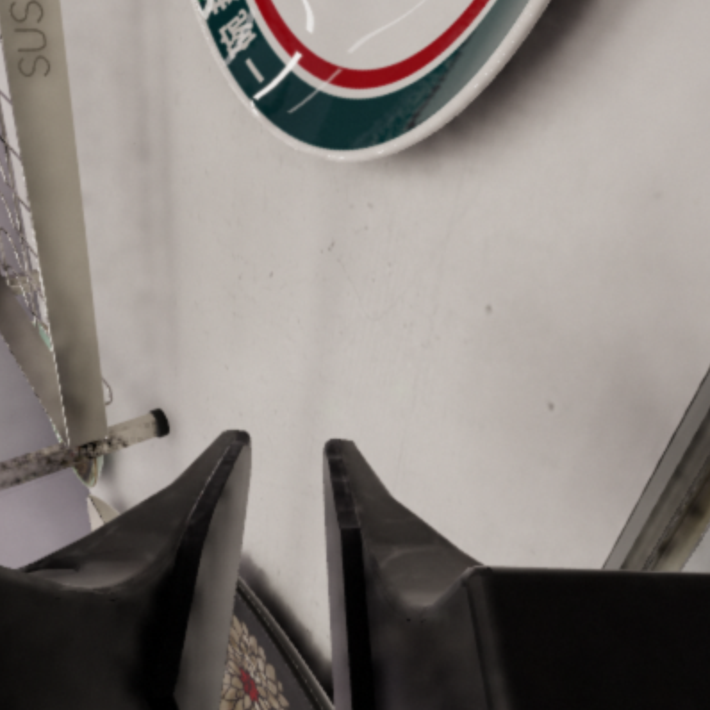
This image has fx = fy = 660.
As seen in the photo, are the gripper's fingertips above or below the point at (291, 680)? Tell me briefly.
The gripper's fingertips appear above the point at (291, 680) in the photo.
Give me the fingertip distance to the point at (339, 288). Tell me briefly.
Approximately 15.6 centimeters.
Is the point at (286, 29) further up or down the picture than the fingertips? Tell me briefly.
In the picture, the point at (286, 29) appears further up.
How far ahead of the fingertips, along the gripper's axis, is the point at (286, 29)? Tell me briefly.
The point at (286, 29) is 17.8 centimeters ahead.
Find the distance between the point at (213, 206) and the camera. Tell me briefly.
Around 36.3 centimeters.
